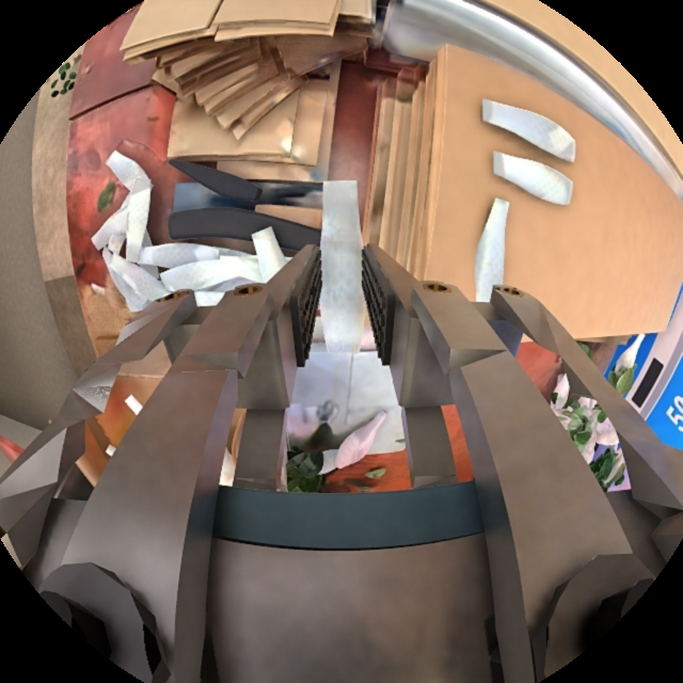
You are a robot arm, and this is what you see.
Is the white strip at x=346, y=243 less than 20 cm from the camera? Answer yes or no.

Yes

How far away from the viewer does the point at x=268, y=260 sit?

19.9 cm

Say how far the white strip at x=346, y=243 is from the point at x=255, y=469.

10.3 cm

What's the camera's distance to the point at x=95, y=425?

16.0 cm

